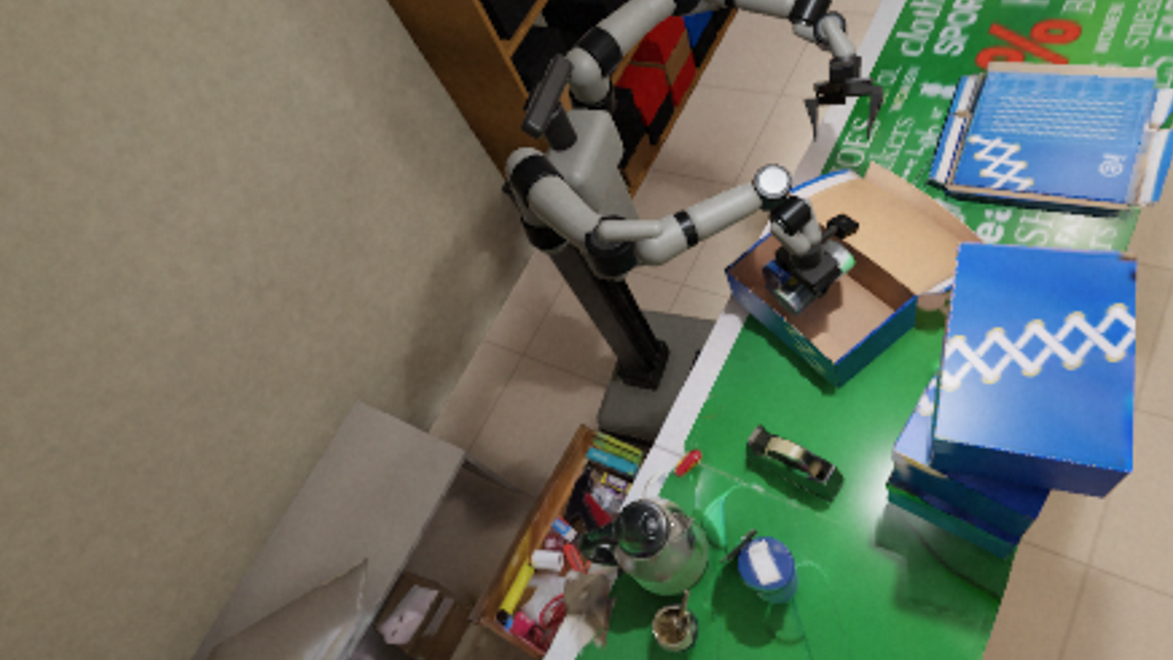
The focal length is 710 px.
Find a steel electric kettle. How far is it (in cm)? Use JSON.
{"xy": [672, 540], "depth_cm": 118.0}
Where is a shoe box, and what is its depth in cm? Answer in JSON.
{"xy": [1024, 398], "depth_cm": 93.1}
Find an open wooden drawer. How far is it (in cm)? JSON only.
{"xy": [489, 605], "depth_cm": 148.5}
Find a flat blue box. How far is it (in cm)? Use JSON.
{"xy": [1053, 111], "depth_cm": 147.9}
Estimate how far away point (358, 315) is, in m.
2.402
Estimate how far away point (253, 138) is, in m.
1.911
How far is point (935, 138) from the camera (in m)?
1.568
